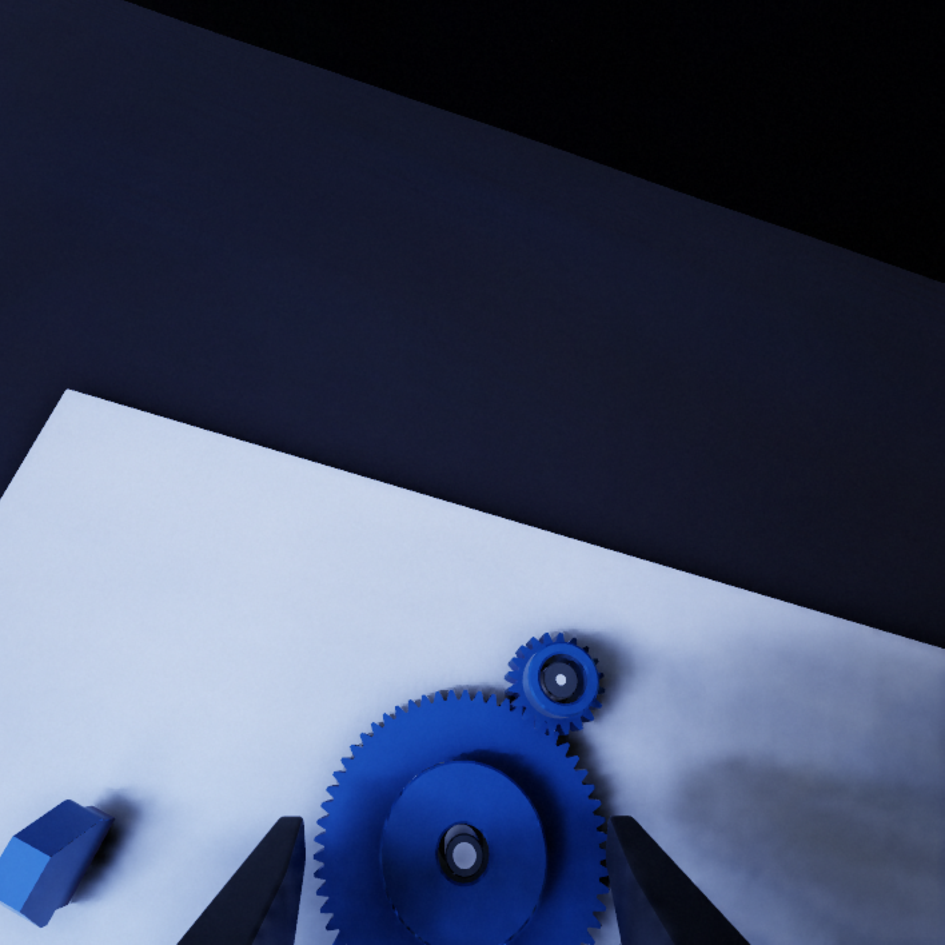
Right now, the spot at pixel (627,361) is 0.141 m from the gripper tips.
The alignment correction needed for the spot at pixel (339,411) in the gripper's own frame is 0.032 m to the left and 0.057 m up.
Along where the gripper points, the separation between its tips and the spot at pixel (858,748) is 0.035 m.
